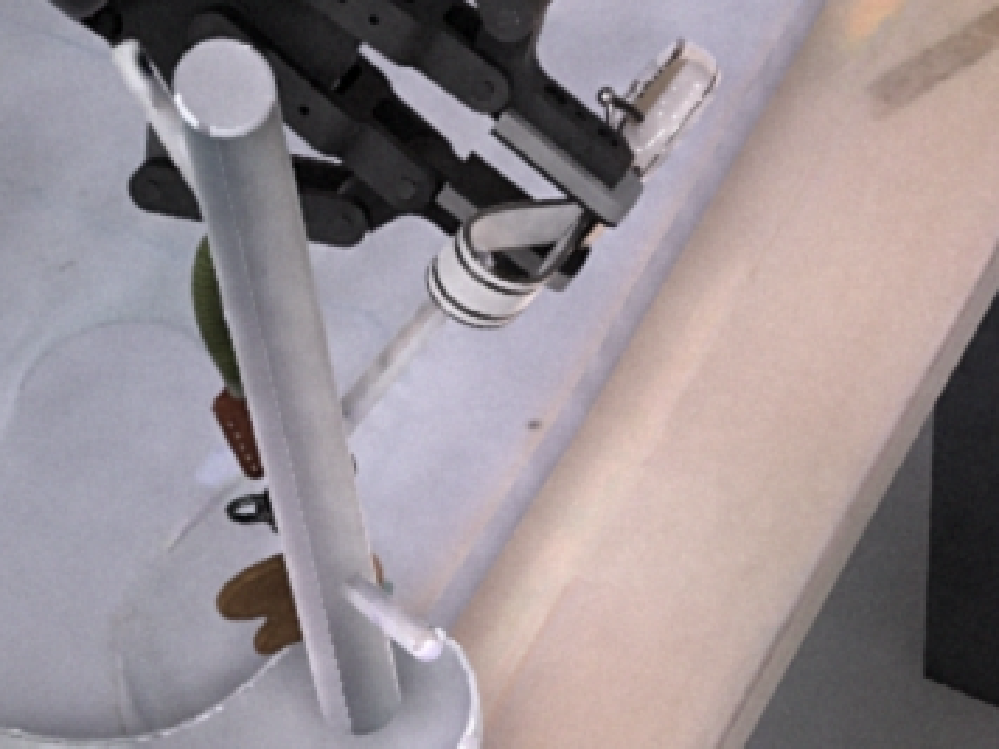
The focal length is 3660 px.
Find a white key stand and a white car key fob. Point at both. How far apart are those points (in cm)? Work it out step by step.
White key stand: at (416, 669), depth ≈ 93.2 cm
White car key fob: at (458, 290), depth ≈ 80.4 cm
Difference across the image ≈ 9.9 cm
Depth difference = 93.2 - 80.4 = 12.8 cm
Total distance = sqrt(difference across the image^2 + depth difference^2) = sqrt(9.9^2 + 12.8^2) = 16.2 cm
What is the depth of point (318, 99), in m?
0.854
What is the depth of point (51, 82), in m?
1.078
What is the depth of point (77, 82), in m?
1.078
